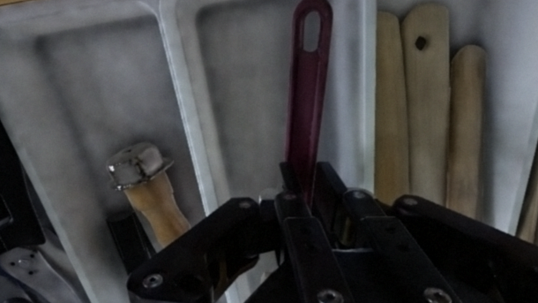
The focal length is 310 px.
(1) How far does the hand need to go straight ahead to be even with the wooden turner near <417, 68>? Roughly is fine.
Solution: 0.04 m
(2) How far does the hand need to go straight ahead to be even with pixel <68, 71>? Roughly is fine.
Solution: 0.05 m
(3) Which side of the fingers is the wooden turner near <417, 68> on, and how far over? Roughly is fine.
Solution: right: 0.07 m
(4) Which way in the onboard image, up or down, gets the tool pointing at the wooden turner near <417, 68>?
Solution: up
(5) What's the depth of the dark red handled spatula near <307, 136> in this frame? Roughly is fine.
Solution: 0.17 m
(6) For alignment with pixel <68, 71>, is a left correction of the hand required? (Y/N)
Solution: Y
(7) What planar move lines the claw up with the dark red handled spatula near <307, 136>, no forward motion? Roughly is fine.
Solution: right: 0.00 m, then up: 0.02 m
